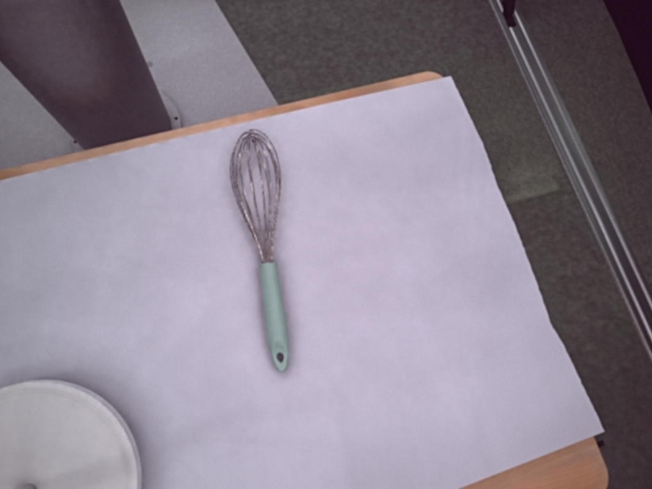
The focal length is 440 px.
How far does the camera sit from the whisk @ (x=275, y=336)? Report lengths in centimetres. Number only. 49.8
How do the spot at pixel (x=230, y=120) and the spot at pixel (x=609, y=320) compare, which is closer to the camera? spot at pixel (x=230, y=120)
Who's closer to the camera, the spot at pixel (x=450, y=17) or the spot at pixel (x=277, y=383)? spot at pixel (x=277, y=383)
Tell me if the spot at pixel (x=563, y=172) is farther away than the spot at pixel (x=65, y=387). True or false? true
